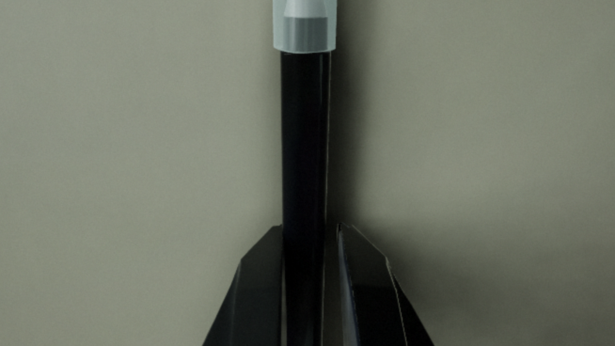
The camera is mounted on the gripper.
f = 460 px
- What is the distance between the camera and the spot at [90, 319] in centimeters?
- 12.3 cm
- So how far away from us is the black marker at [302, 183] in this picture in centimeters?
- 9.4 cm
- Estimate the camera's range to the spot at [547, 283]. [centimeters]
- 12.0 cm
